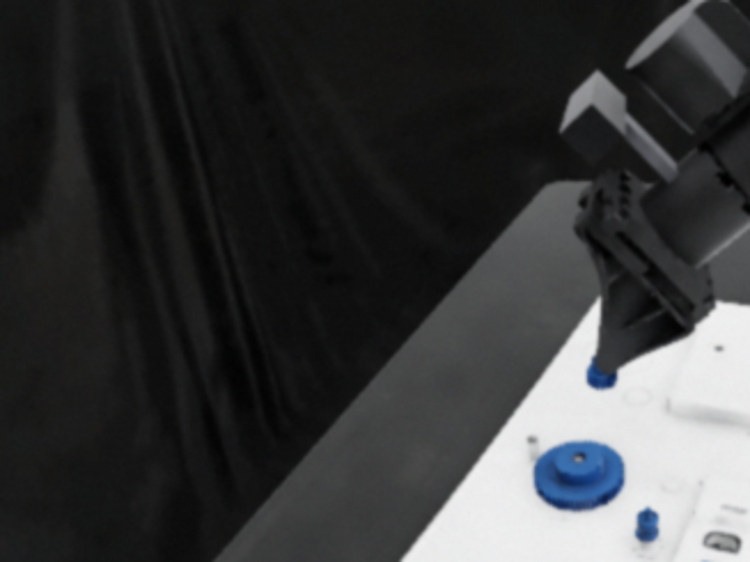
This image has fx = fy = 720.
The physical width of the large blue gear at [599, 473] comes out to 2.3 in.
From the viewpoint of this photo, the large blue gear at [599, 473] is 18.0 in away.
